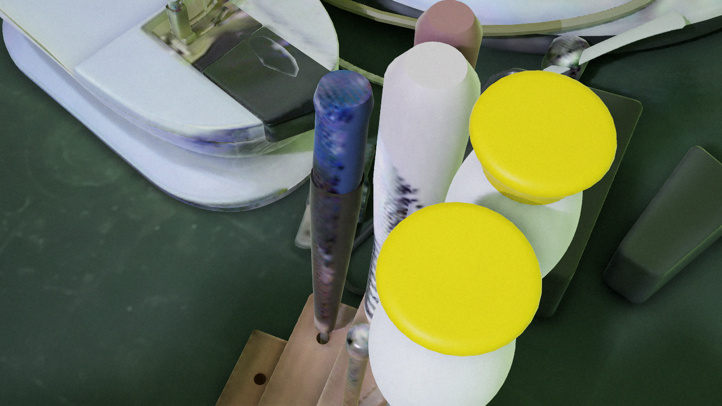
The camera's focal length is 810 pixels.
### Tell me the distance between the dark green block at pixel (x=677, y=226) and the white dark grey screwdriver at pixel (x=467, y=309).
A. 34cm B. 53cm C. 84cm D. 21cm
D

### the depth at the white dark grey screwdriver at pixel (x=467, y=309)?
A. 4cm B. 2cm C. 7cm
C

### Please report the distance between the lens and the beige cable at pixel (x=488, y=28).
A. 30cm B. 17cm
A

